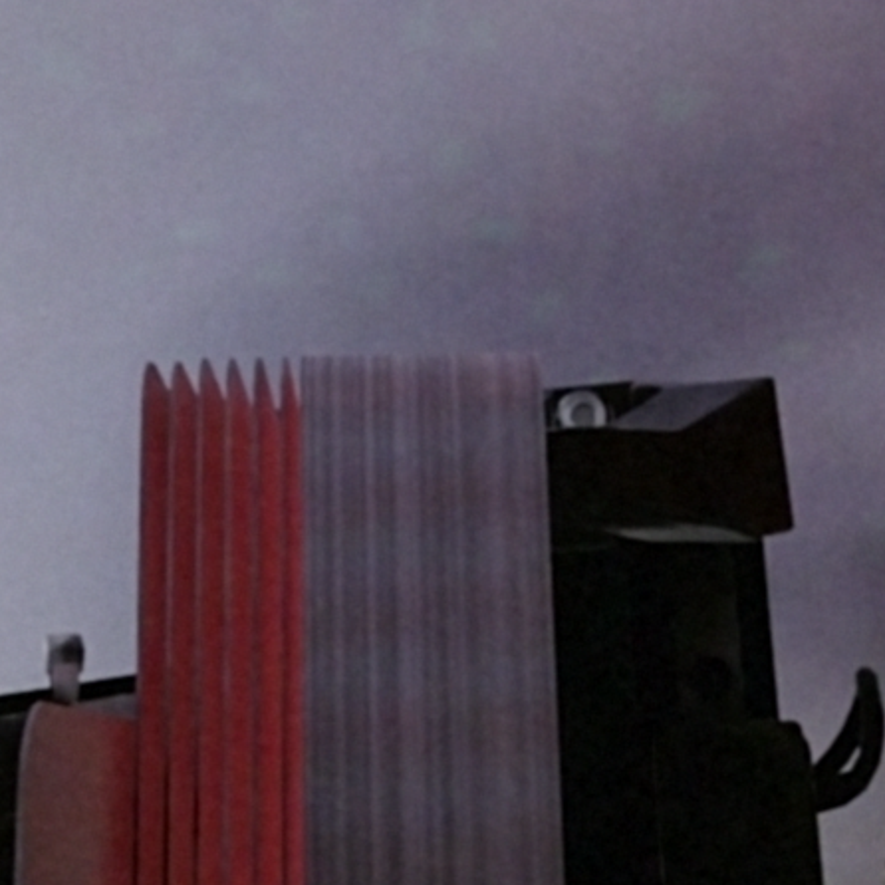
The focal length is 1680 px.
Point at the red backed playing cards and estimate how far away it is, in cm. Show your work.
Position in the image: (447, 602)
Endpoints: (302, 742), (557, 740)
Span in the image = sqrt((557 - 302)**2 + (742 - 740)**2) = 255 px
True span ~ 1.3 cm
Distance from the camera = focal length * true span / span in the image = 1680 * 1.3 / 255 = 8.6 cm
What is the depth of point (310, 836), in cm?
8.4
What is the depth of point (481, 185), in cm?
61.2
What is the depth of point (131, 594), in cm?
65.0
